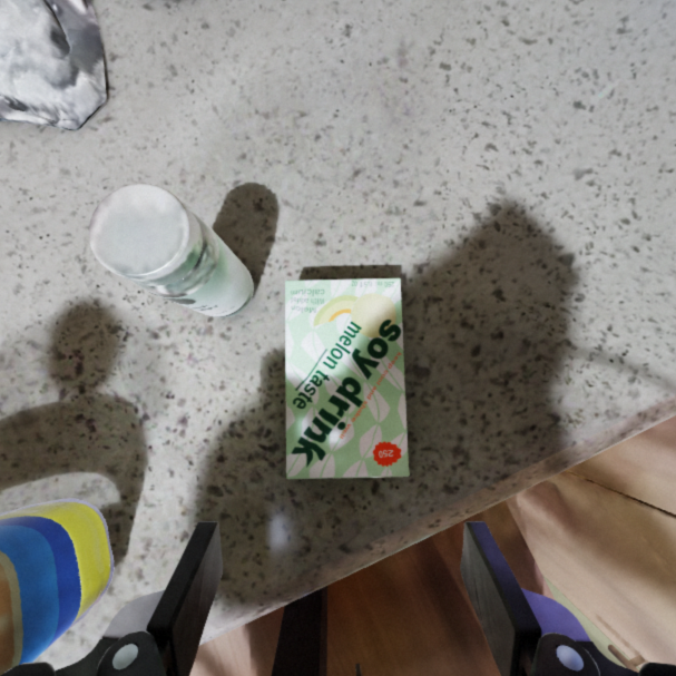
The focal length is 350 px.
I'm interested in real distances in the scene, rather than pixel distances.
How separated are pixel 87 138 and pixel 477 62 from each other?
0.931ft

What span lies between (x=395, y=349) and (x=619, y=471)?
431 mm

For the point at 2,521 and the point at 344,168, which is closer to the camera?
the point at 2,521

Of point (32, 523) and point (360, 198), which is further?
point (360, 198)

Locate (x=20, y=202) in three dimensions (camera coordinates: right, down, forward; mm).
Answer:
(-220, -94, 242)

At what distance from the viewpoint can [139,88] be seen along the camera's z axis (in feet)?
0.822

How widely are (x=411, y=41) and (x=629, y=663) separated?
3.090 feet

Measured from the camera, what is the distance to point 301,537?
0.730 ft

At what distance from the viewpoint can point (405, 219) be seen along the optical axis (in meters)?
0.243

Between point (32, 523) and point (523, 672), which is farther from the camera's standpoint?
point (32, 523)

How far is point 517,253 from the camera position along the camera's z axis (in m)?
0.241

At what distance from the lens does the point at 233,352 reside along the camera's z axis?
0.233m

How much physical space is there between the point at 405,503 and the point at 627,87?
1.081ft

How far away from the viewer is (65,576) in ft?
0.584

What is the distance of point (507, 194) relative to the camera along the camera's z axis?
0.245 meters

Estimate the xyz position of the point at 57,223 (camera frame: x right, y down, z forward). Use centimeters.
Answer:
(-19.3, -7.9, 24.0)

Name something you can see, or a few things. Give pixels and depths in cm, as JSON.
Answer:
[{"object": "small spice jar", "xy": [203, 293], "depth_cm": 16.7}, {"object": "green juice box", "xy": [356, 359], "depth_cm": 19.5}]

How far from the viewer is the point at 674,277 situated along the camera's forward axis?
0.789 feet
